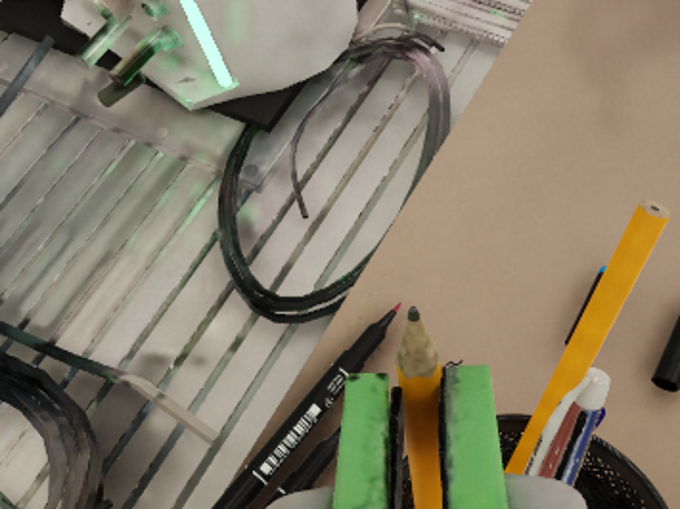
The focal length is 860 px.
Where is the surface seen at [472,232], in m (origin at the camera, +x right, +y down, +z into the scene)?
(0.058, -0.010, 0.376)

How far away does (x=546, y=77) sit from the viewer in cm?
41.5

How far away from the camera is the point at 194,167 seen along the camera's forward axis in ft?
1.959

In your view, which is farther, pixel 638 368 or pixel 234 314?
pixel 234 314

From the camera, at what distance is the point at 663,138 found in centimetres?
38.8

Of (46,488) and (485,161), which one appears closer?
(485,161)

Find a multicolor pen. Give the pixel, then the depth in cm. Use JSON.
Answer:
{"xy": [554, 441], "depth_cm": 22.1}

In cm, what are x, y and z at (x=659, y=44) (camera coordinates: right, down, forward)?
(15.7, -10.3, 41.6)

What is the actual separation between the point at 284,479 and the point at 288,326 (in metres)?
0.199

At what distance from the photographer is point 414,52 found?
602mm

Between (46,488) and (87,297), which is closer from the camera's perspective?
(46,488)

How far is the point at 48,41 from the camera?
62.6 cm

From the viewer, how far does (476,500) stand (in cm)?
11.7

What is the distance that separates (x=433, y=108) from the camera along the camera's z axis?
57.4 centimetres

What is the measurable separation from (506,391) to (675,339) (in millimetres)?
68

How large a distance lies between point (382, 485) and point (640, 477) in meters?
0.121

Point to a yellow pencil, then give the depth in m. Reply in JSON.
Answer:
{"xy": [633, 253], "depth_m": 0.188}

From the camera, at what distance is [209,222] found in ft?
1.877

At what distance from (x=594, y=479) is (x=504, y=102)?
215mm
